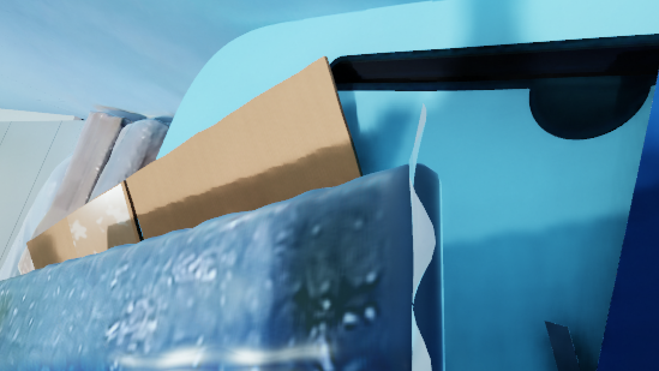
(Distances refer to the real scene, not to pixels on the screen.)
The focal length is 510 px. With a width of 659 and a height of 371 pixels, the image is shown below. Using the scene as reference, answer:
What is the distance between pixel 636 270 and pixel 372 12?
20.7 centimetres

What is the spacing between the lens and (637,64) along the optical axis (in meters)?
0.186

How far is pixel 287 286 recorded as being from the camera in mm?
121

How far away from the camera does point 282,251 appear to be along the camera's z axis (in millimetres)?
126

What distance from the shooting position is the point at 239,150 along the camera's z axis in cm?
27.8

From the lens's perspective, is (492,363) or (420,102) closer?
(492,363)

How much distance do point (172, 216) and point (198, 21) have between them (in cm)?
17.6

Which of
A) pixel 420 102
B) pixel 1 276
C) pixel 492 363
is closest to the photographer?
pixel 492 363

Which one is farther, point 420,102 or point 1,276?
point 1,276

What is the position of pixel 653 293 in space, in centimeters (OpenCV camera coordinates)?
(8.3, 2.8, 12.2)

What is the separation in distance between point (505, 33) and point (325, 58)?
3.31 inches

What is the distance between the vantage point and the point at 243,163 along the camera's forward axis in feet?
0.911

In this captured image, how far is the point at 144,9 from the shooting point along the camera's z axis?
0.429m

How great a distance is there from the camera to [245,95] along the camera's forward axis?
34.5 cm

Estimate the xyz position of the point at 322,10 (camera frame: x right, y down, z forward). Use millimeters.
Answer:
(-3, -110, 319)

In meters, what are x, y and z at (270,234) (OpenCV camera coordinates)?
(-0.014, 0.012, 0.131)

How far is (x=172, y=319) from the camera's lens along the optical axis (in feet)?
0.490

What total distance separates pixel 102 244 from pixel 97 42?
310mm

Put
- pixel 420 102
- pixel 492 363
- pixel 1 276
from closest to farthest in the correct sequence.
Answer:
pixel 492 363
pixel 420 102
pixel 1 276

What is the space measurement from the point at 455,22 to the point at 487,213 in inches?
3.95

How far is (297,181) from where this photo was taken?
0.259 meters

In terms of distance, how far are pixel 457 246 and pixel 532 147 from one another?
4.9cm
